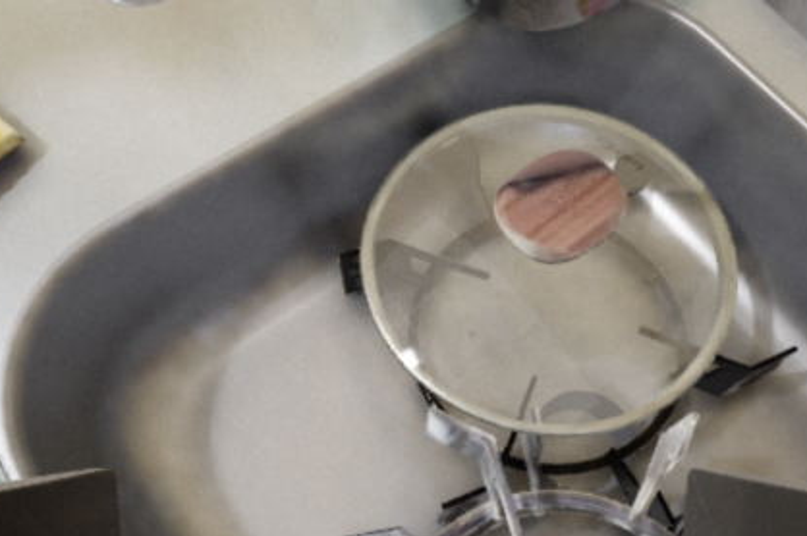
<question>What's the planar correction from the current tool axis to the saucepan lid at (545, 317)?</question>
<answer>right 0.065 meters and down 0.042 meters</answer>
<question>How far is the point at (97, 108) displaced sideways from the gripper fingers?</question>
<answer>left 0.144 meters</answer>
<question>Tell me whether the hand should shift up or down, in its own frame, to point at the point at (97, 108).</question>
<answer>up</answer>
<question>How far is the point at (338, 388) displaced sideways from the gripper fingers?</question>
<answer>left 0.035 meters</answer>
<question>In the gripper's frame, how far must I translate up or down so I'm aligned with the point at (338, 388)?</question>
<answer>down 0.097 meters</answer>
